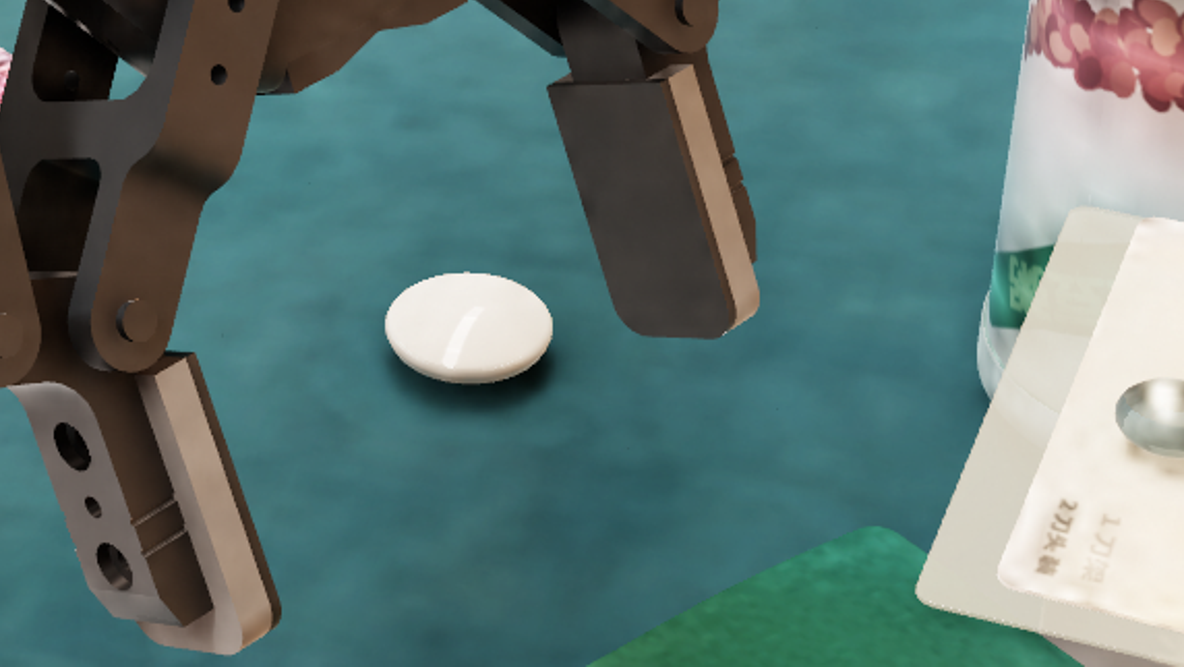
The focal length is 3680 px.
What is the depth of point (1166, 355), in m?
0.528
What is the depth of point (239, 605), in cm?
44.1
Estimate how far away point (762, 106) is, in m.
0.730
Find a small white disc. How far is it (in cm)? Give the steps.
Pixel: (493, 334)
Endpoints: (385, 328), (552, 328)
Apparent size = 552 - 385 = 167 px
Real size ~ 3.0 cm
Distance from the camera = focal length * real size / apparent size = 3680 * 3.0 / 167 = 66.1 cm
